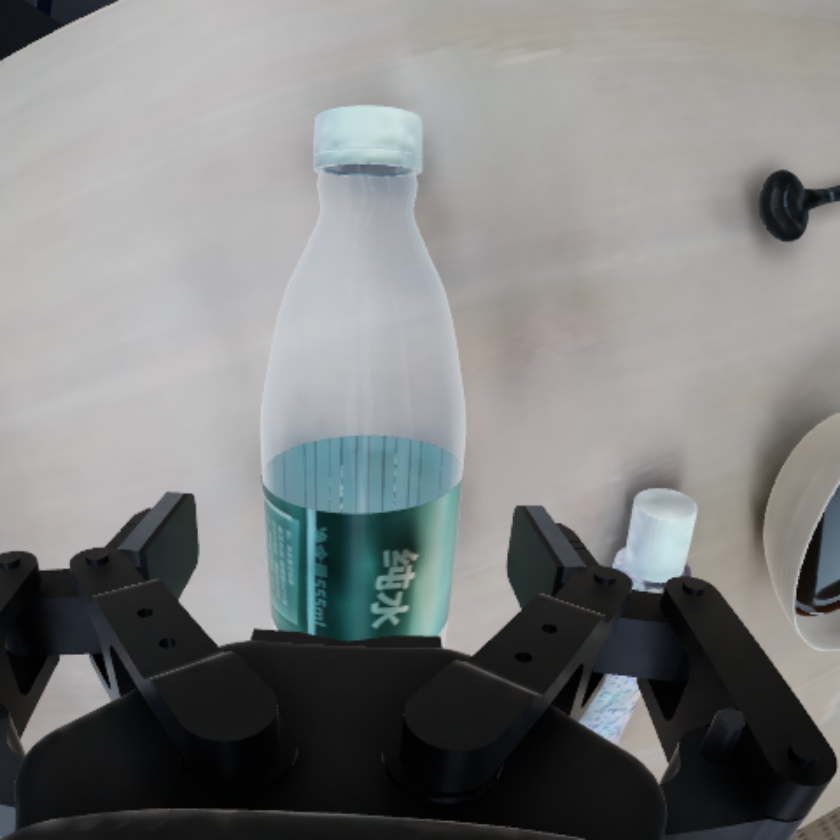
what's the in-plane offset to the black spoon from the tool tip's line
0.183 m right; 0.110 m up.
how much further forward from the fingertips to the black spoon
0.054 m.
